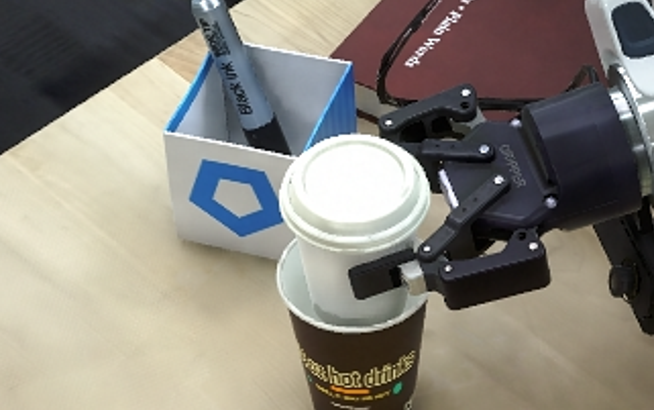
1. Please tell me the depth of the marker at (237, 60) as seen from the camera. Use m. No need to be exact.
1.7 m.
2. Which is at less depth: pixel (235, 35) or pixel (133, 60)?
Pixel (235, 35) is closer to the camera.
3. How far would I have to move to get from the marker at (237, 60) to pixel (316, 364) in a straight line? Use m. No need to be exact.
Roughly 0.2 m in a straight line.
4. Checking: how far is the dark brown paper cup at (361, 384) from my camera right now? Use m. No need to be exact.
The camera is 1.6 m from the dark brown paper cup at (361, 384).
5. Pixel (316, 364) — depth? Use m. No need to be exact.
I'd estimate 1.6 m.
